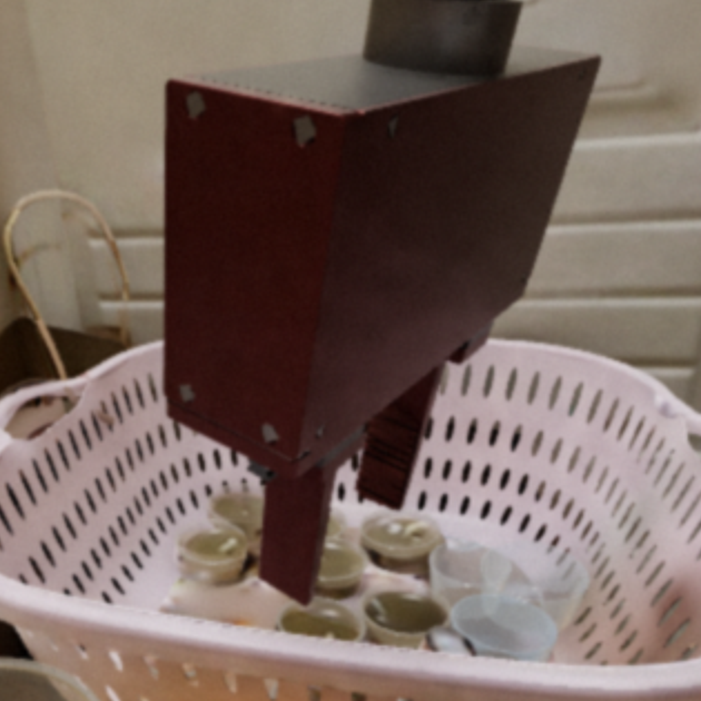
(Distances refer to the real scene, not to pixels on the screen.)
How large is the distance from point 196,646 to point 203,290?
0.315 ft

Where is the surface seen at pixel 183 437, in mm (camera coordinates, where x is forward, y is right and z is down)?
(452, -110, 56)

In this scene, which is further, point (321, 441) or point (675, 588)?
point (675, 588)

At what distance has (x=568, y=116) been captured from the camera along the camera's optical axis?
258 millimetres

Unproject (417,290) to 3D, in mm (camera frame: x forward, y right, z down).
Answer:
(197, 16, -15)

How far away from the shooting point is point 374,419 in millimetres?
298

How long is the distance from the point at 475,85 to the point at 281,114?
0.192ft

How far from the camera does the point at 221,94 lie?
5.78 inches

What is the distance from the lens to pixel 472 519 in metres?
0.455

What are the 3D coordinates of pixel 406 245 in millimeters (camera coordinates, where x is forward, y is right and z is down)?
(180, 12, -24)

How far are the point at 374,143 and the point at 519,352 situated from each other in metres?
0.323

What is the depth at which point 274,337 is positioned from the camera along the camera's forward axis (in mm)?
160

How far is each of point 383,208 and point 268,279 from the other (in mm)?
29

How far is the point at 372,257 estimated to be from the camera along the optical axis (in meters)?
0.166

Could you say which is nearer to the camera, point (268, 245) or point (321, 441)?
point (268, 245)

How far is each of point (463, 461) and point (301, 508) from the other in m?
0.248

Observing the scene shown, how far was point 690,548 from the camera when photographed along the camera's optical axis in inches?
11.84

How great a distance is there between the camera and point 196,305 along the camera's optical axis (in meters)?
0.169

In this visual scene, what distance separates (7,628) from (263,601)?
0.158 meters

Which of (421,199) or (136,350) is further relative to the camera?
(136,350)

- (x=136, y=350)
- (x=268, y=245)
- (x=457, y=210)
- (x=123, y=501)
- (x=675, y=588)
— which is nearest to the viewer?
(x=268, y=245)

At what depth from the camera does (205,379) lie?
176mm

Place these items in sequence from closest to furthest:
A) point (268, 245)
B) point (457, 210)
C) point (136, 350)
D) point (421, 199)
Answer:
point (268, 245) < point (421, 199) < point (457, 210) < point (136, 350)
